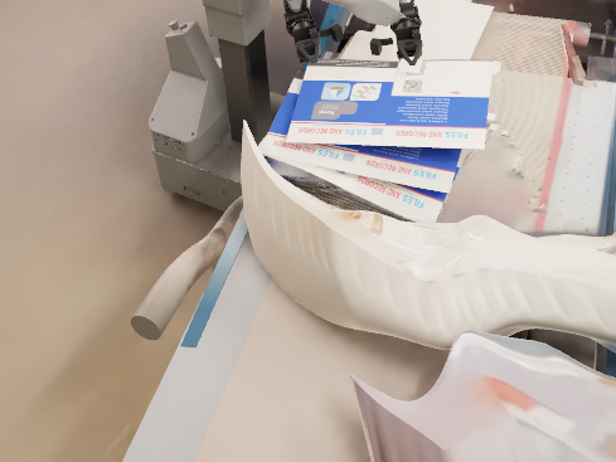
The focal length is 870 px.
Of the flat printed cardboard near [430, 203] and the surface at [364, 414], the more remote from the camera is the flat printed cardboard near [430, 203].
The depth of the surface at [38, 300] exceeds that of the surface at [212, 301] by 102 cm.
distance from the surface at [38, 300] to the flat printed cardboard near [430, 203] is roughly 158 cm
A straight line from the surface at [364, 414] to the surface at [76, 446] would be 129 cm long.
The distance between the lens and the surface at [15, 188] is 344 cm.
